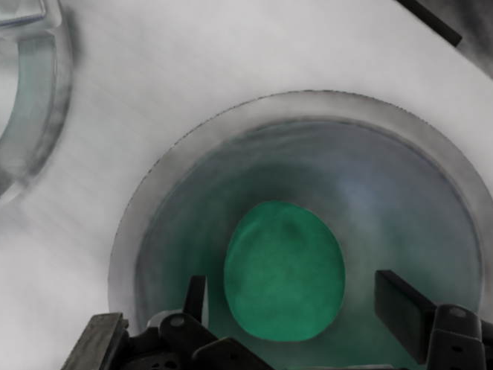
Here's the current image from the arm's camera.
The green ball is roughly 5.6 centimetres across.
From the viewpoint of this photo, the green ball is 14.6 centimetres away.
